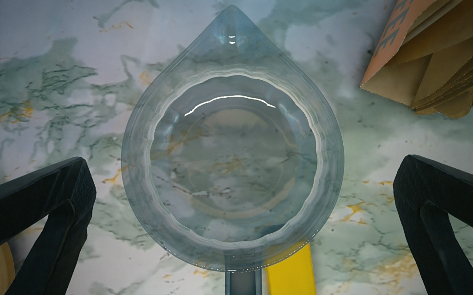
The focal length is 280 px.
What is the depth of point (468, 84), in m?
0.153
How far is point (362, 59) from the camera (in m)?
0.193
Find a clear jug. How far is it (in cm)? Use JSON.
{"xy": [262, 126], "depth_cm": 18.9}
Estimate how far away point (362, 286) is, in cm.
18.9
